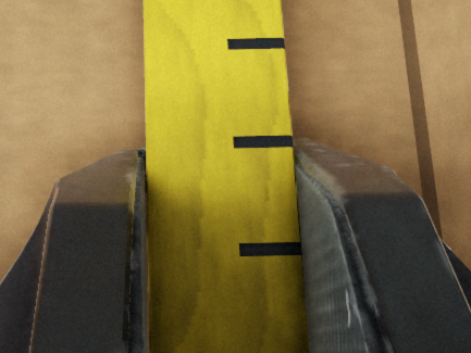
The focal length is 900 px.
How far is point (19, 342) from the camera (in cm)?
7.2
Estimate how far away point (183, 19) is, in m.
0.104
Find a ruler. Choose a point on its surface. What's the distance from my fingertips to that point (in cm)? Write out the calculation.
Where the fingertips would meet: at (212, 163), depth ≈ 10.8 cm
Ruler: at (203, 173), depth ≈ 9.7 cm
Ahead = object depth − fingertip depth = 9.7 − 10.8 = -1.1 cm
Right of the fingertips ≈ -0.2 cm
Down from the fingertips ≈ 0.1 cm
Straight-line distance = √(ahead² + right² + down²) = √((-1.1)² + (-0.2)² + 0.1²) = 1.1 cm
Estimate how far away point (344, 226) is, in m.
0.074
